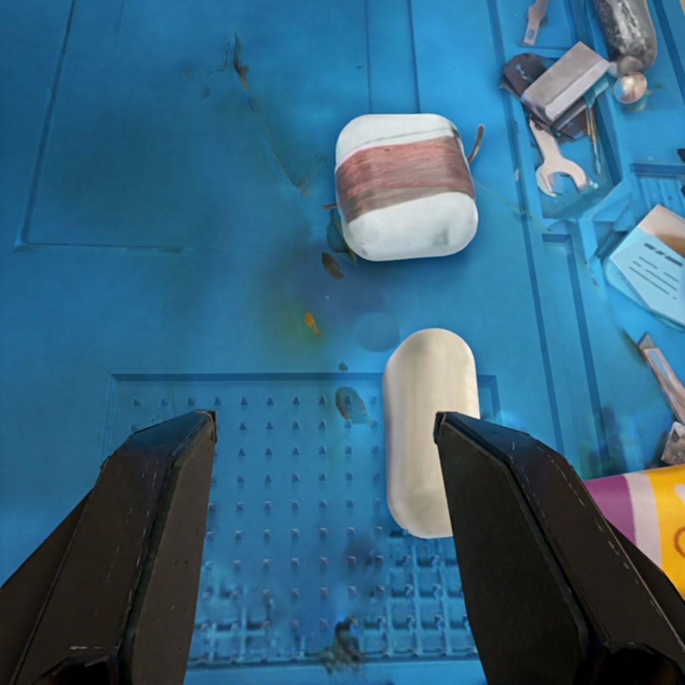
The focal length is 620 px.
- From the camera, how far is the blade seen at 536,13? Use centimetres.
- Somewhere near 26.4 centimetres.
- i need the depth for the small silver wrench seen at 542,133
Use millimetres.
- I'd say 239 millimetres.
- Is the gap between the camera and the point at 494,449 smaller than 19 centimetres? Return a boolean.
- true
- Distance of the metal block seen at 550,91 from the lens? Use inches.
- Approximately 9.3 inches.
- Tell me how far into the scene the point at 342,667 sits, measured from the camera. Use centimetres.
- 15.8 centimetres or so.
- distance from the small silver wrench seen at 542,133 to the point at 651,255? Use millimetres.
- Around 62 millimetres, point to point.
